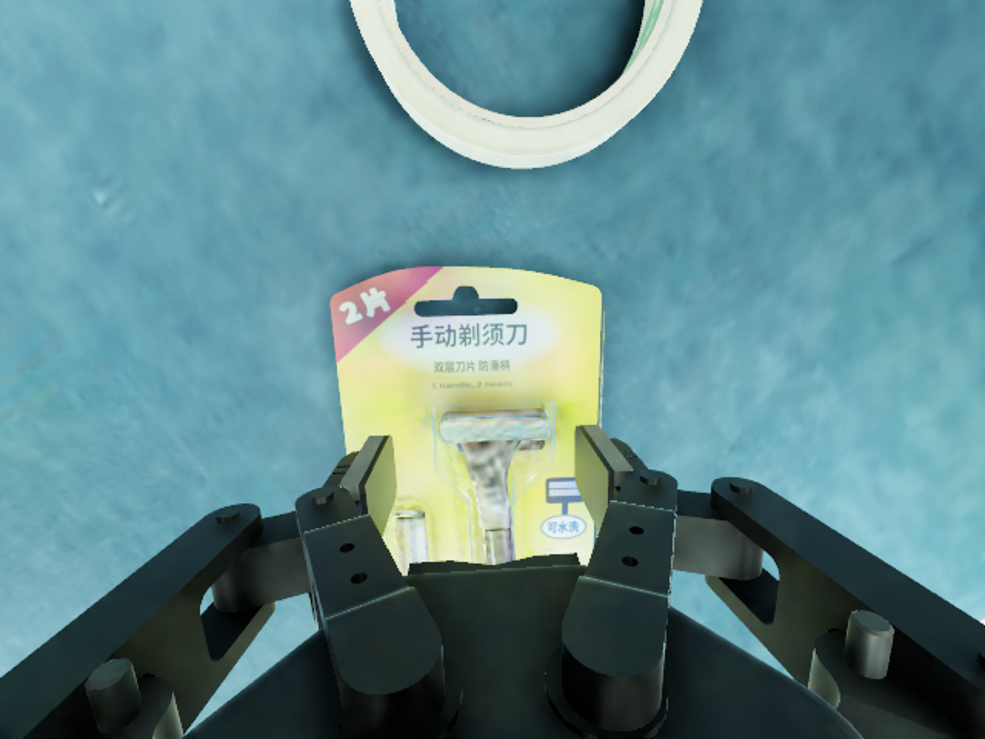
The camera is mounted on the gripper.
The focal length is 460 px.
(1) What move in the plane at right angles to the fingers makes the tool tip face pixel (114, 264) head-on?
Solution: left by 12.6 centimeters, up by 6.2 centimeters
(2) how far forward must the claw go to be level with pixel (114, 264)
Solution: roughly 2.7 centimeters
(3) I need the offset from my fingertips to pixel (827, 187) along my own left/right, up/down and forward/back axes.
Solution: right by 11.8 centimeters, up by 8.8 centimeters, forward by 2.4 centimeters
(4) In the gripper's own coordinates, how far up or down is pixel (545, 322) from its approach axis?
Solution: up by 4.2 centimeters
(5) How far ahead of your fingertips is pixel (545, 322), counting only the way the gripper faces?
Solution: roughly 2.0 centimeters
